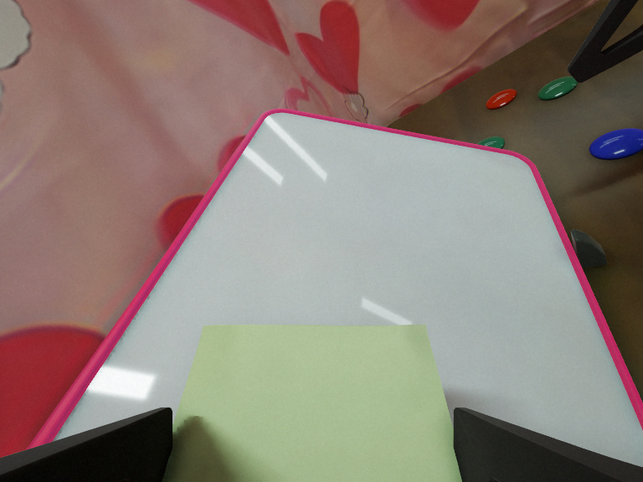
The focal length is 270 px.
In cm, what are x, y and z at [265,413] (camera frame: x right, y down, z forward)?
(-1.5, 4.8, 7.4)

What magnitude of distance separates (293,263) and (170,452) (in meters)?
0.13

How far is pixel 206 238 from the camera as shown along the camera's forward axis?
7.61 inches

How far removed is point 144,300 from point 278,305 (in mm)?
81

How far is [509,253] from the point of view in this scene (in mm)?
208

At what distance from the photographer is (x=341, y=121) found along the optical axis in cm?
30.0

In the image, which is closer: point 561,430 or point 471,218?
point 561,430

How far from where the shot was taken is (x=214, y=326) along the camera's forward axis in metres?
0.09

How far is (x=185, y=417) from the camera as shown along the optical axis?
0.07m

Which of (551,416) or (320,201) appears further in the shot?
(320,201)

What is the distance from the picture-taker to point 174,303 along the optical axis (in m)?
0.16

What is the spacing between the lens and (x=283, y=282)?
0.582ft

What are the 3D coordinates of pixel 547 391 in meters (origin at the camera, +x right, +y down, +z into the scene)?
(0.128, 0.085, 0.150)

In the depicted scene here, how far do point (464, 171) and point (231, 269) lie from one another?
9.38 inches

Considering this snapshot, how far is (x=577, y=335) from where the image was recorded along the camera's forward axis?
172 millimetres

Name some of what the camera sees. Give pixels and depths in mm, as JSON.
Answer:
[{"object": "green round magnet", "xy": [562, 83], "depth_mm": 336}, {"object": "red round magnet", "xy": [501, 99], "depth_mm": 391}, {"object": "blue round magnet", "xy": [630, 145], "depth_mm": 245}, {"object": "dark grey whiteboard stand", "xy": [582, 243], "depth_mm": 199}]

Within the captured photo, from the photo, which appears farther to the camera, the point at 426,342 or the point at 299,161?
the point at 299,161

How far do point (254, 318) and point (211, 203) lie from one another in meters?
0.10
